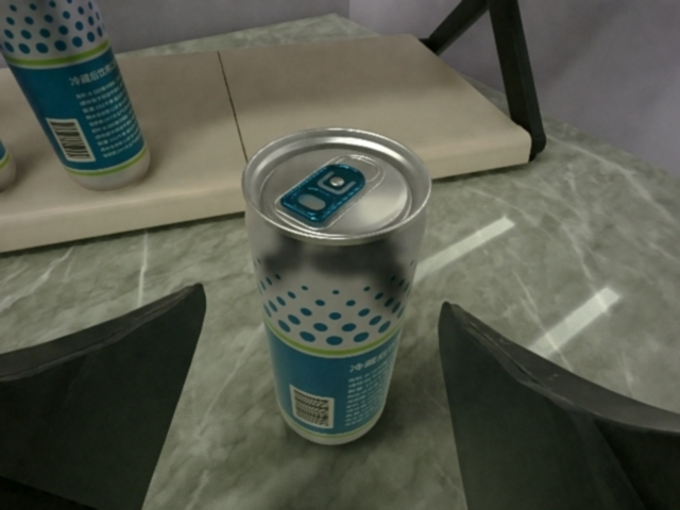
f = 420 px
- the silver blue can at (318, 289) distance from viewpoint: 10.9 cm
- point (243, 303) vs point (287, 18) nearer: point (243, 303)
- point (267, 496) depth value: 17.8 cm
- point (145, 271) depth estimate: 26.6 cm
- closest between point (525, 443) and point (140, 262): point (525, 443)
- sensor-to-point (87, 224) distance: 27.2 cm
